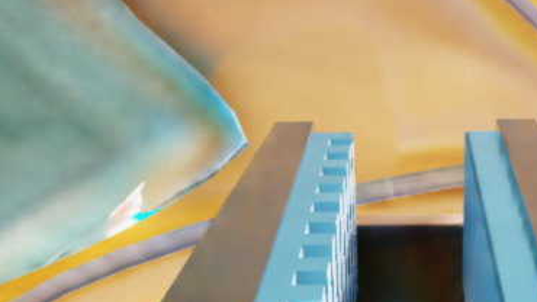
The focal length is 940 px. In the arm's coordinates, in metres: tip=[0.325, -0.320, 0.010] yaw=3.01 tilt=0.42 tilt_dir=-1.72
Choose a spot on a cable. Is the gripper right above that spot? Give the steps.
Cable: at (111, 262)
Spot straight below the gripper: (404, 226)
Gap right in the picture ~ -0.044 m
Gap up in the picture ~ -0.005 m
Picture right, in the arm's axes = (cos(yaw), sin(yaw)) = (cos(3.01), sin(3.01)) = (-0.991, 0.131)
Picture up, in the arm's axes = (-sin(yaw), cos(yaw)) = (-0.131, -0.991)
Move = gap right * picture right + gap up * picture up = -0.044 * (-0.991, 0.131) + (-0.005) * (-0.131, -0.991) = (0.044, -0.001) m
Target = tip + move = (0.325, -0.320) + (0.044, -0.001) = (0.369, -0.321) m
Distance to move = sqrt(0.044**2 + (-0.001)**2) = 0.044 m
Lined up (within 0.02 m)? 0.044 >= 0.02, so no
